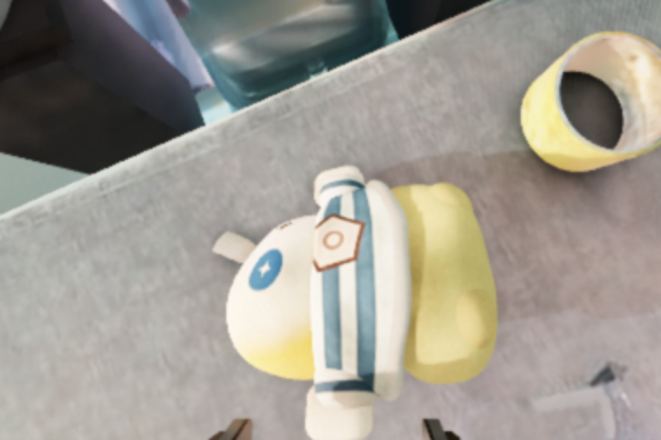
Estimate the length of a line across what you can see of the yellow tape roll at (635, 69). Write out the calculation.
Physical span ~ 8.3 cm
Edge pixels: (580, 41), (620, 161)
Span in the image = sqrt((620 - 580)**2 + (161 - 41)**2) = 126 px
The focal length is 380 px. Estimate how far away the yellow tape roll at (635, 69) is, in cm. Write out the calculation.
Distance = focal length * physical span / span in the image = 380 * 8.3 / 126 = 25.0 cm
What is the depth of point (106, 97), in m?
0.369
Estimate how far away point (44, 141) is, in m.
0.398
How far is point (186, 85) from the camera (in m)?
0.621
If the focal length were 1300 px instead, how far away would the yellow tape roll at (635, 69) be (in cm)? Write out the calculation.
Distance = focal length * physical span / span in the image = 1300 * 8.3 / 126 = 85.6 cm
